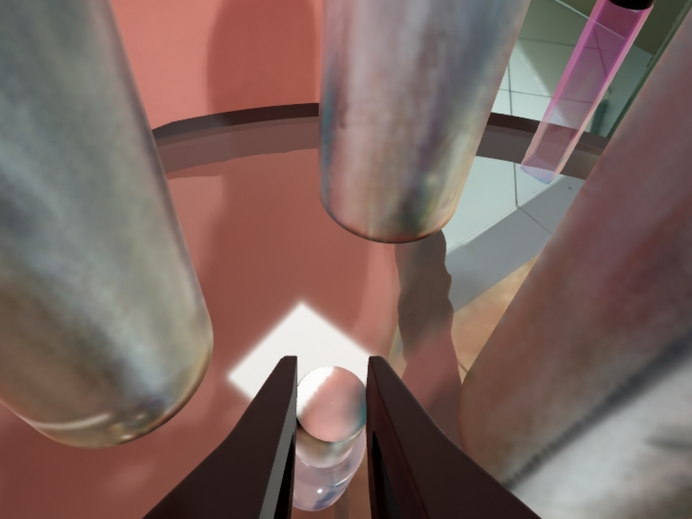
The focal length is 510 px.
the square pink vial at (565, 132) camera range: 22.8 centimetres
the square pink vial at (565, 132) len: 8.7 centimetres
